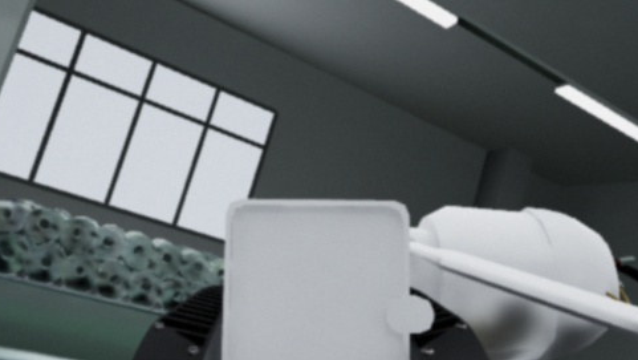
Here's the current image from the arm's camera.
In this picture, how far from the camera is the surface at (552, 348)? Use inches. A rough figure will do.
9 inches
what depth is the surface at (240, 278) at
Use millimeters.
155 millimeters
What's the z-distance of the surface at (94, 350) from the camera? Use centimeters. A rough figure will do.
55 centimeters
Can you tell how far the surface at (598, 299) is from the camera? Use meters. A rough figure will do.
0.17 meters
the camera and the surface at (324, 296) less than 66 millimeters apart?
nope
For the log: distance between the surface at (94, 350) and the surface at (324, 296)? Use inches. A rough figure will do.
20 inches
